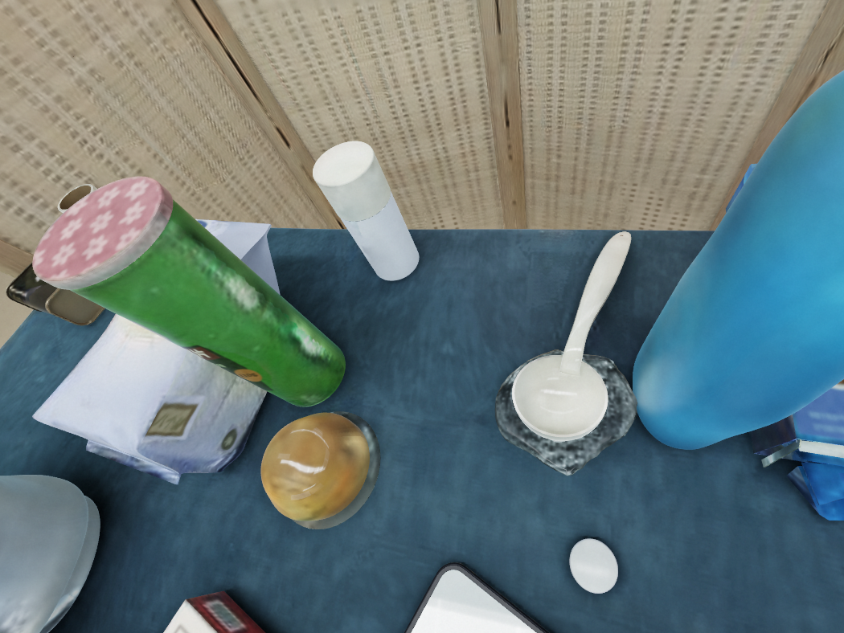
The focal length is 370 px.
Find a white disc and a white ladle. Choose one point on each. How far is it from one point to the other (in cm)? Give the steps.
White disc: at (601, 574), depth ≈ 23.4 cm
White ladle: at (597, 405), depth ≈ 27.6 cm
Offset in the image plane ≈ 9.8 cm
Depth offset = 27.6 - 23.4 = 4.2 cm
Total distance = √(offset in the image plane² + depth offset²) = √(9.8² + 4.2²) = 10.7 cm
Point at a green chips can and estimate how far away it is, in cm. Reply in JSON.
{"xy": [223, 323], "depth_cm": 23.1}
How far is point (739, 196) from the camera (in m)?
0.14
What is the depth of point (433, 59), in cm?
71.2
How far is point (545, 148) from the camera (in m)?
0.85
